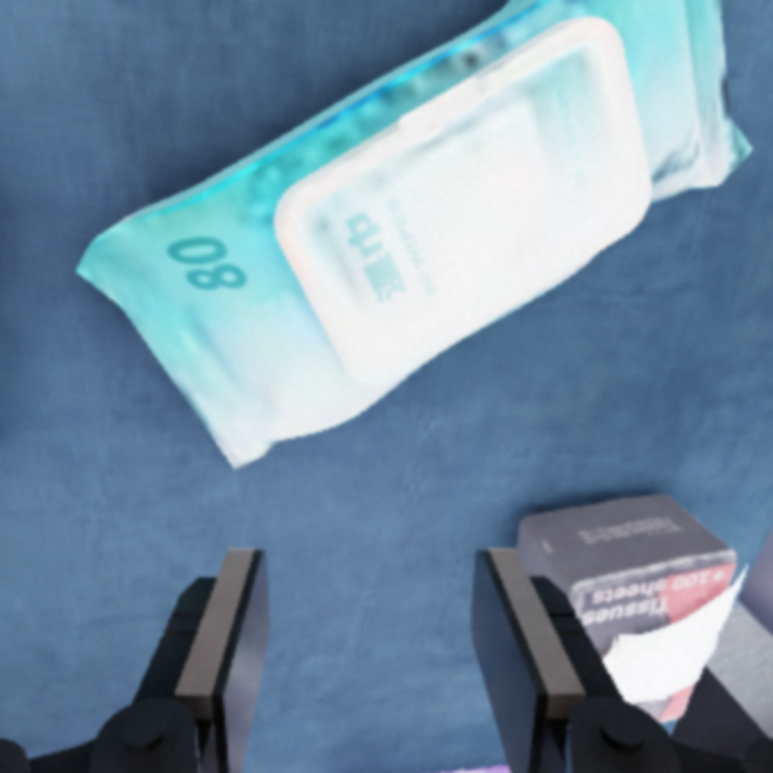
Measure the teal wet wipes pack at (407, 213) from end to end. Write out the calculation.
Actual span: about 20.1 cm
Opposite edges: (161, 365), (720, 22)
Apparent span = sqrt((720 - 161)^2 + (365 - 22)^2) = 656 px
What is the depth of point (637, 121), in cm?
16.6
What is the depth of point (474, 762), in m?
0.387
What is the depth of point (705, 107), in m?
0.195
